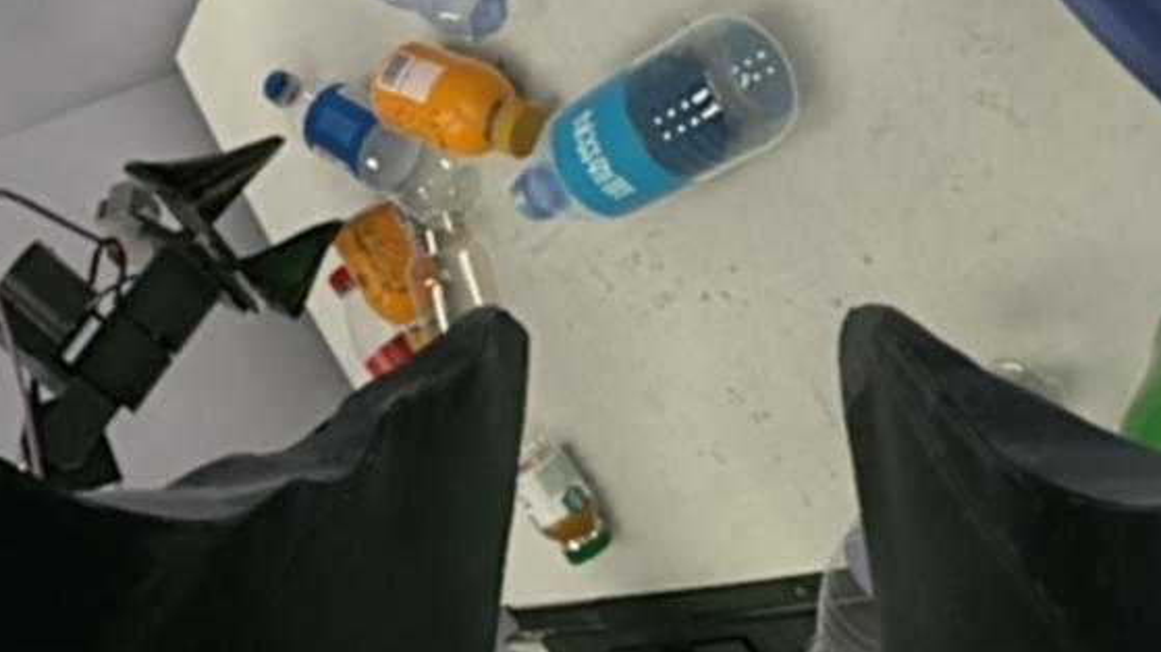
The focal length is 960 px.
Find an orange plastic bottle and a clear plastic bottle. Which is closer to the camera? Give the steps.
Orange plastic bottle: pixel (410, 84), depth ≈ 60.9 cm
Clear plastic bottle: pixel (657, 154), depth ≈ 48.5 cm
Compare the depths: 48.5 < 60.9
Answer: clear plastic bottle
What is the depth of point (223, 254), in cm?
58.2
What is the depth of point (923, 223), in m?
0.49
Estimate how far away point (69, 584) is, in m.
0.04
